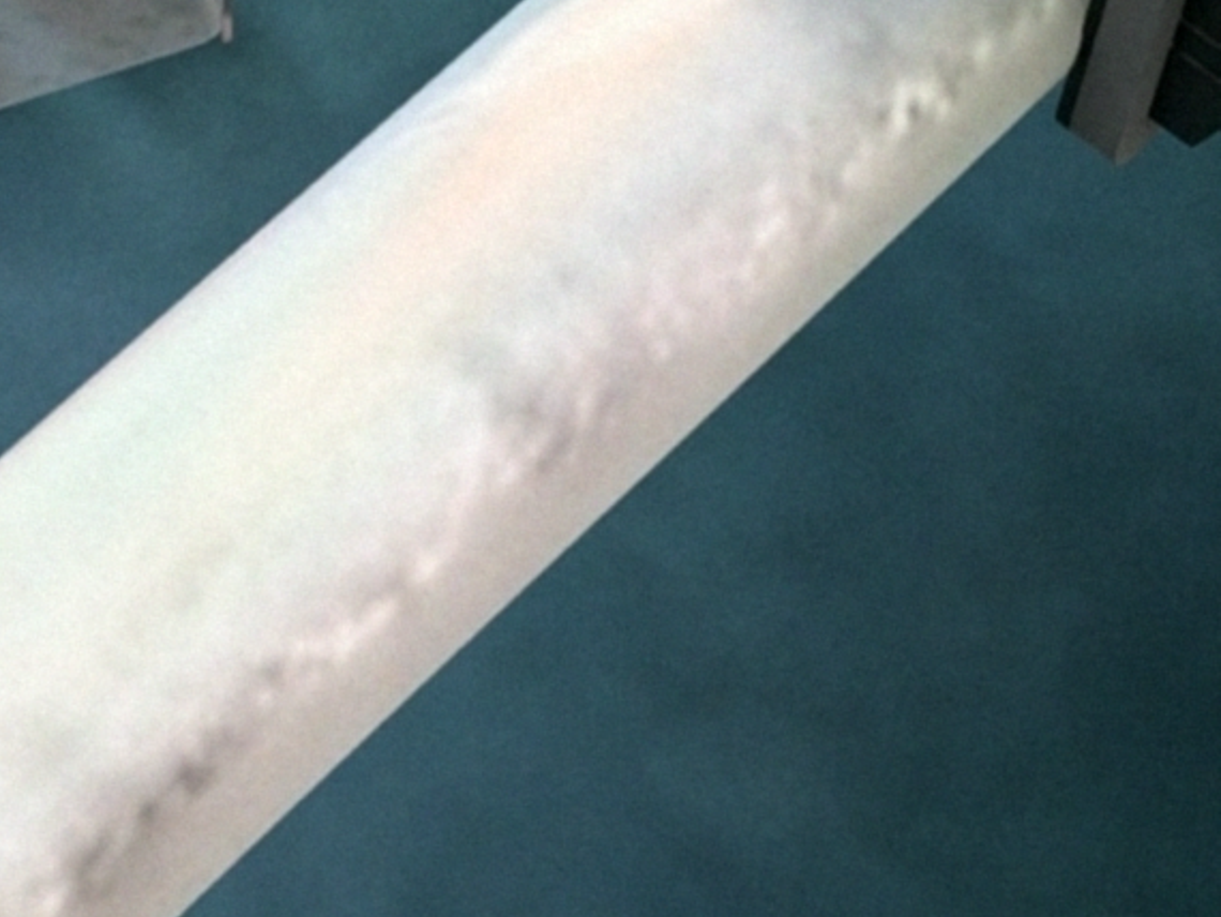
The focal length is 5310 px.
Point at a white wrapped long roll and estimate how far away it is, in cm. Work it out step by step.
Location: (575, 311)
Edges: (244, 246), (522, 591)
Apparent span = sqrt((522 - 244)^2 + (591 - 246)^2) = 443 px
True span: about 3.6 cm
Distance = focal length * true span / apparent span = 5310 * 3.6 / 443 = 43.2 cm
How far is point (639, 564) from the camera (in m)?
0.545
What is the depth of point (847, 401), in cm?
55.5
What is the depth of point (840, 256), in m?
0.443
